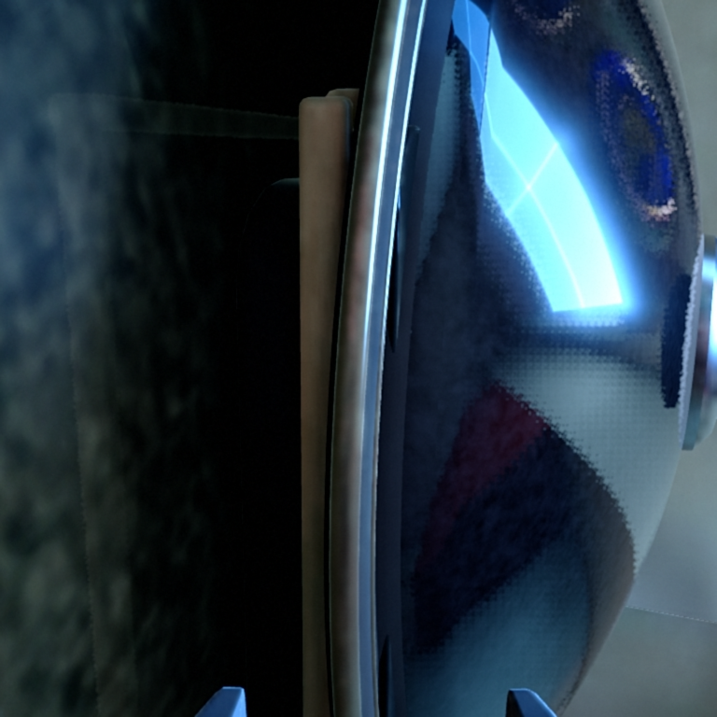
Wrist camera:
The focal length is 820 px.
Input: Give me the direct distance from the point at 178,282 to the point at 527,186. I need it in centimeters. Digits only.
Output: 6.6
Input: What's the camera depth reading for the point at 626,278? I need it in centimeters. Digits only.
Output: 17.8
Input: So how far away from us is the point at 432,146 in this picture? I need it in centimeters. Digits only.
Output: 13.9
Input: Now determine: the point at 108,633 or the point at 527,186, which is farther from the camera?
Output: point at 527,186
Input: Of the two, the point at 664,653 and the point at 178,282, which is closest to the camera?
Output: point at 178,282
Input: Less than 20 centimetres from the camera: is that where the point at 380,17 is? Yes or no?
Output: yes
